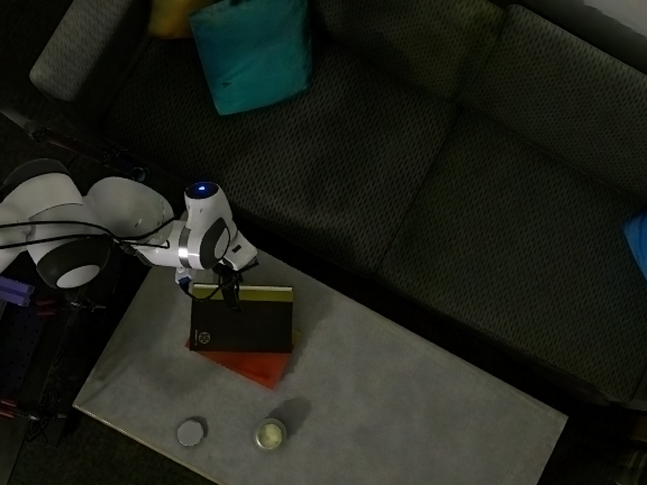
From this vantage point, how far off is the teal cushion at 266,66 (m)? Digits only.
2.02
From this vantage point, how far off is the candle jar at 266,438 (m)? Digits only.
1.99
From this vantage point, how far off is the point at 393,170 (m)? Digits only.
2.19
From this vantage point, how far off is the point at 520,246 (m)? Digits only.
2.19
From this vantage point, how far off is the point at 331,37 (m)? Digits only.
2.18
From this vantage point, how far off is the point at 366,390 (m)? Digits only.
2.06
